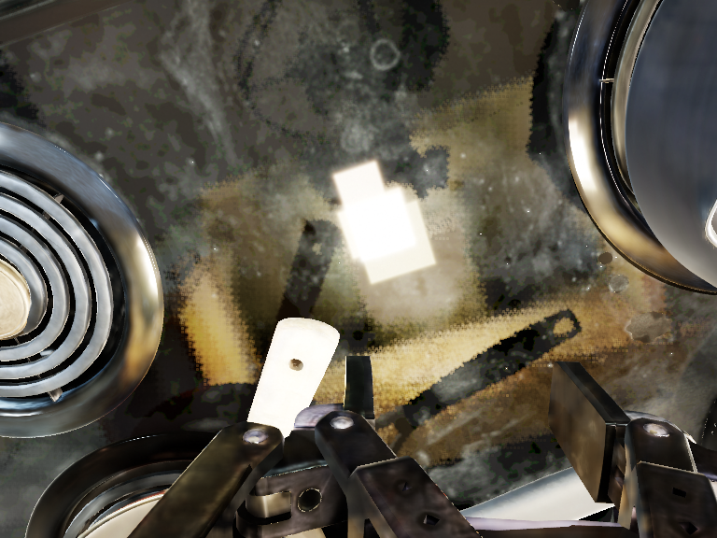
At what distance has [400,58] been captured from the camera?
278 millimetres

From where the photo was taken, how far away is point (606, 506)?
0.28 meters

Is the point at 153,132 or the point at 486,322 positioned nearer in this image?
the point at 153,132

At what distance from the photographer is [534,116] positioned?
28.9 centimetres

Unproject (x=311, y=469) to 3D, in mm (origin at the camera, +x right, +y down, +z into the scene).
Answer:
(-10, 41, 113)

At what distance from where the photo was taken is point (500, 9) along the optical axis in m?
0.27

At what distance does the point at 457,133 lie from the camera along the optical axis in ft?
0.95

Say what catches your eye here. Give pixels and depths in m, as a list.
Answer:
- stove burner coil (19, 303): 0.304 m

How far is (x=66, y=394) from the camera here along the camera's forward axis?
1.123ft

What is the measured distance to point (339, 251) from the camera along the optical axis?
1.023 ft

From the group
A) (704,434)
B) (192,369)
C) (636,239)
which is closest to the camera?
(636,239)

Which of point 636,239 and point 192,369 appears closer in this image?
point 636,239

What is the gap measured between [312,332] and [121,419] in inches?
7.40

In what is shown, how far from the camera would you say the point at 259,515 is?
0.11 meters

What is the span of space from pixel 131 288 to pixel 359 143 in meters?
0.15

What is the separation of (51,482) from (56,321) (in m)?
0.13

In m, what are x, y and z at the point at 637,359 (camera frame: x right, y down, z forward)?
(0.172, 0.055, 0.339)

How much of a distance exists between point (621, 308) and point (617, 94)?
0.12 metres
